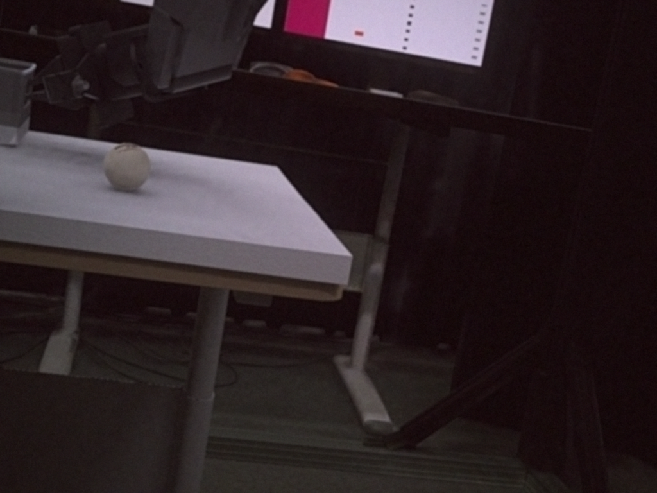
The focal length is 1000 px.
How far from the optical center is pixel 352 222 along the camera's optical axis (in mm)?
2981

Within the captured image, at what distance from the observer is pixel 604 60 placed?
2324mm

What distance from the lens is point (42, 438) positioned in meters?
1.211

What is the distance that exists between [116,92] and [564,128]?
126.8cm

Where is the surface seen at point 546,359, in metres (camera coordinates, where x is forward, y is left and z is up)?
(2.081, -0.453, -0.234)

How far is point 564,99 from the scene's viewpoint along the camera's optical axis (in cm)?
234.2

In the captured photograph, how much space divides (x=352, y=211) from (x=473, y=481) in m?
1.091

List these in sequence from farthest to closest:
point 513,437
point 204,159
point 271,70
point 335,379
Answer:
1. point 335,379
2. point 513,437
3. point 271,70
4. point 204,159

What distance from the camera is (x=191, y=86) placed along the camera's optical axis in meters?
0.940

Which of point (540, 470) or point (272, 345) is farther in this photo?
point (272, 345)

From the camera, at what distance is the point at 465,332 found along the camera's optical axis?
7.964 ft

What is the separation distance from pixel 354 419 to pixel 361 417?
0.163 ft

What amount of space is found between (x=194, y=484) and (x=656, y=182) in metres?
1.534

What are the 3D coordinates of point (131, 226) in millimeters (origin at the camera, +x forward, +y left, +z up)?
(708, 139, 14)

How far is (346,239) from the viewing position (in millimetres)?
2610

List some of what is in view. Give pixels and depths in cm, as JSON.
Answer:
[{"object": "white table tennis ball", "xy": [136, 169], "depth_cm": 84.1}]

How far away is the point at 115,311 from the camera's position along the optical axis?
2885 millimetres

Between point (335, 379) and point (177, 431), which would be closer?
point (177, 431)
